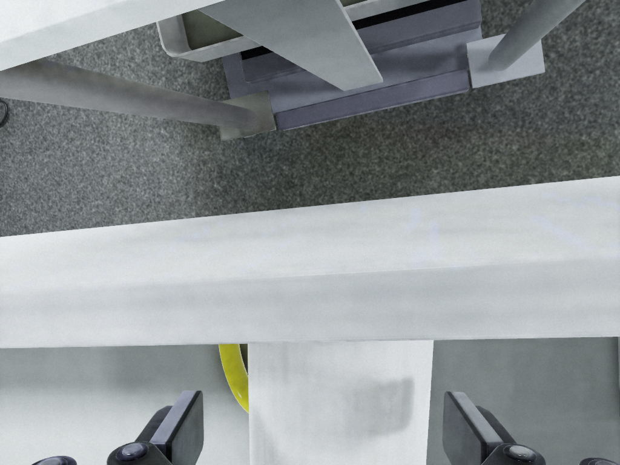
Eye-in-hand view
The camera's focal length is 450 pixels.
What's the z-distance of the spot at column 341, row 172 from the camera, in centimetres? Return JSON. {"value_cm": 93.7}
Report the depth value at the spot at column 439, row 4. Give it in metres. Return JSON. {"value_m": 0.749}
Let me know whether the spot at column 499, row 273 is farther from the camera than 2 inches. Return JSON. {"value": true}
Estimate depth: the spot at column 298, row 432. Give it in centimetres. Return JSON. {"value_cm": 17.0}
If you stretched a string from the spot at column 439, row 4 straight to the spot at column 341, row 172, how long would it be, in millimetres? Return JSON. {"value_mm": 348}
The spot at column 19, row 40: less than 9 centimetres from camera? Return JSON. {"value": false}
